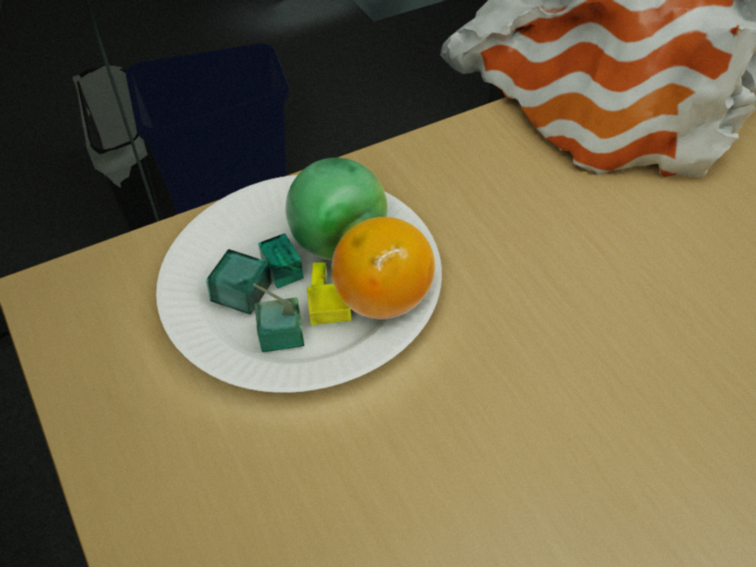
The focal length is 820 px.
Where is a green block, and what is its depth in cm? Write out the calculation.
Pixel: (282, 254)
Edges: (272, 237), (290, 283)
Apparent span = √((290 − 272)² + (283 − 237)²) = 49 px
True span ≈ 4.0 cm
Depth = focal length × true span / apparent span = 820 × 4.0 / 49 = 66.9 cm
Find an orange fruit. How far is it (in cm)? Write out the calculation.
Pixel: (403, 257)
Edges: (331, 268), (434, 268)
Apparent span = 434 − 331 = 103 px
True span ≈ 7.8 cm
Depth = focal length × true span / apparent span = 820 × 7.8 / 103 = 62.1 cm
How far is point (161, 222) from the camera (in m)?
0.72
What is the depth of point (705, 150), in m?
0.74
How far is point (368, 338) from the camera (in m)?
0.64
